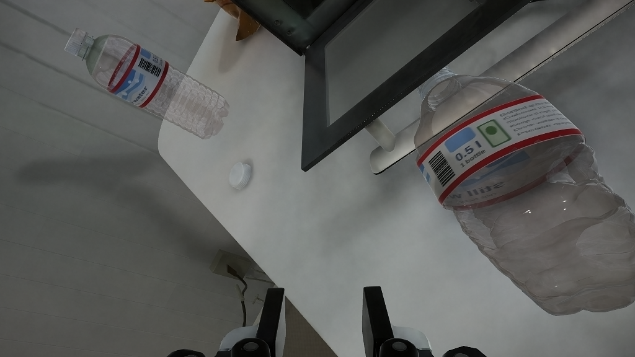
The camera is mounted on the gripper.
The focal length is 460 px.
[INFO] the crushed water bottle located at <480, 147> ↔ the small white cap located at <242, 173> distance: 31 centimetres
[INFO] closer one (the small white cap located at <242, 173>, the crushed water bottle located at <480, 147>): the crushed water bottle
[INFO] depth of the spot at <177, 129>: 72 centimetres
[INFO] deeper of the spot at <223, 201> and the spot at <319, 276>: the spot at <223, 201>
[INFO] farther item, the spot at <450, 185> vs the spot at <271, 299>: the spot at <450, 185>
